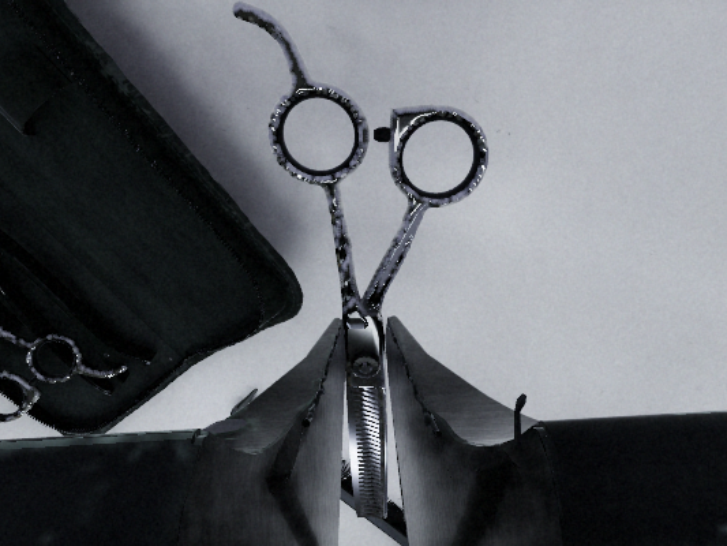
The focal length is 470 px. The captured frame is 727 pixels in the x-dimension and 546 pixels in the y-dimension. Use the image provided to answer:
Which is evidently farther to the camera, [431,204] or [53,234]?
[53,234]

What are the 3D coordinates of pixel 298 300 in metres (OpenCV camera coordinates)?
(-0.030, 0.013, 0.217)

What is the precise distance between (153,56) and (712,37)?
26.5cm

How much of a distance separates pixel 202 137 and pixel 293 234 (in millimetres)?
65

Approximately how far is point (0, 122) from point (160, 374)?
0.15 m

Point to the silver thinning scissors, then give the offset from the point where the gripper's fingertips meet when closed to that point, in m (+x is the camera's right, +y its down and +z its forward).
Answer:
[366, 352], offset (0.001, 0.012, 0.003)

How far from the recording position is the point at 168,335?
10.50 inches

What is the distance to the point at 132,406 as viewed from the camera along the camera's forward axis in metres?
0.27

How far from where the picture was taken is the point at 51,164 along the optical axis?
22.1 cm

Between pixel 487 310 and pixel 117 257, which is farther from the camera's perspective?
pixel 487 310

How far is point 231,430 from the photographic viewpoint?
6.8 centimetres

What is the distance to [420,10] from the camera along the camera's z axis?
0.21 meters

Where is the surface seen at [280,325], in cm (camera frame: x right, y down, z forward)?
(-4.8, 3.0, 27.2)

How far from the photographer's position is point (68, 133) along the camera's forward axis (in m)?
0.20

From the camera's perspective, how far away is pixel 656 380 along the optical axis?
0.957 ft

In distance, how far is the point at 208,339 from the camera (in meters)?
0.26

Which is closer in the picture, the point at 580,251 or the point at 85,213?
the point at 85,213

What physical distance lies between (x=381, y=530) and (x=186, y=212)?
257 millimetres
